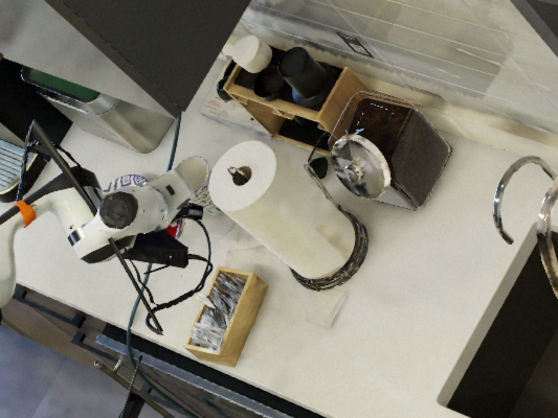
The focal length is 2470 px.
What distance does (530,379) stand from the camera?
4600 mm

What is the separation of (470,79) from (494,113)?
134mm

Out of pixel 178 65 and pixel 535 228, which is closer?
pixel 178 65

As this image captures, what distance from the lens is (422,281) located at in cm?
454.0

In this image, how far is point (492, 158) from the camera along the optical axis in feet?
15.061

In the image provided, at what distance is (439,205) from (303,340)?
35.8 cm

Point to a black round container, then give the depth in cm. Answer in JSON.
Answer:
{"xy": [274, 87], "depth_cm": 468.5}

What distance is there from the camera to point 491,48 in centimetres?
415.2

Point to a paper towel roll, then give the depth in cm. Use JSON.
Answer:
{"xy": [294, 234], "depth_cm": 449.8}

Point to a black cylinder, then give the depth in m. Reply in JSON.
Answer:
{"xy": [303, 78], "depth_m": 4.568}

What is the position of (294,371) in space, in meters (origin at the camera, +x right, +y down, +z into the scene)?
(0.029, 0.303, 4.595)

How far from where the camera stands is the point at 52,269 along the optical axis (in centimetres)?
503.8

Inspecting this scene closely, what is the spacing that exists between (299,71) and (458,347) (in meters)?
0.591

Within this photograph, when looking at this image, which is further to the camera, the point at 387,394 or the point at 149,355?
the point at 149,355

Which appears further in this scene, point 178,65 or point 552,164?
point 552,164

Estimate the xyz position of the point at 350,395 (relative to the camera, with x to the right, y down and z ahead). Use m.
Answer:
(0.130, 0.340, 4.503)

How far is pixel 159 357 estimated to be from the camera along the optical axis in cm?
485.2

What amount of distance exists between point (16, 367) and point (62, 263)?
1199mm

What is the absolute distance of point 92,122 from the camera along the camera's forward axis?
5.040 m

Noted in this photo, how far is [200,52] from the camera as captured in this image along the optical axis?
4.185 m
